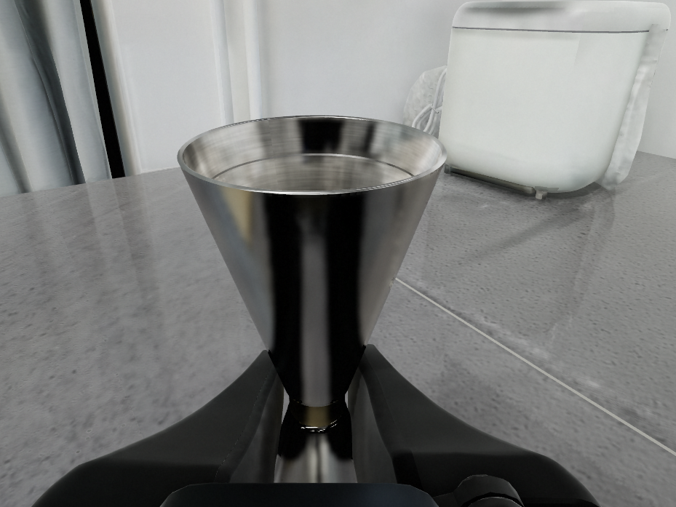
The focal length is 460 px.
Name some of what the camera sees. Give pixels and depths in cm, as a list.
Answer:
- rice cooker (586,85): 45.7 cm
- silver metal jigger (258,182): 10.2 cm

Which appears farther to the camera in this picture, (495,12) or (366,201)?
(495,12)

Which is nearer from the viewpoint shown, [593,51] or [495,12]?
[593,51]

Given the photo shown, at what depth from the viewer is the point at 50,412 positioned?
0.771 ft

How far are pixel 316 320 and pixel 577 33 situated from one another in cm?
47.6

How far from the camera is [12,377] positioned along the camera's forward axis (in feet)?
0.84

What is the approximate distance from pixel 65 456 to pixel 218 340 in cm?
10.1

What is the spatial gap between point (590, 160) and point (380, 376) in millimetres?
489

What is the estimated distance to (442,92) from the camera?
2.229 ft

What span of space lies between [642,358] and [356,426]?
25.3 cm

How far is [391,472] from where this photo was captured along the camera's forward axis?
0.06 m

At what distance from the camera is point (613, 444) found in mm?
228

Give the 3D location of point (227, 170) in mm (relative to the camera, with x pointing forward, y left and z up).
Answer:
(95, 23, 17)

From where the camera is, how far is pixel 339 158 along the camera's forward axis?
104mm

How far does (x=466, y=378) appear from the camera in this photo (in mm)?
265

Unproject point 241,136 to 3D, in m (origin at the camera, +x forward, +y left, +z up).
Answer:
(0.097, 0.020, 0.025)

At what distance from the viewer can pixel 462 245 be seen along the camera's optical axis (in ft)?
1.36

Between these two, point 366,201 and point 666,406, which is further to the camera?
point 666,406
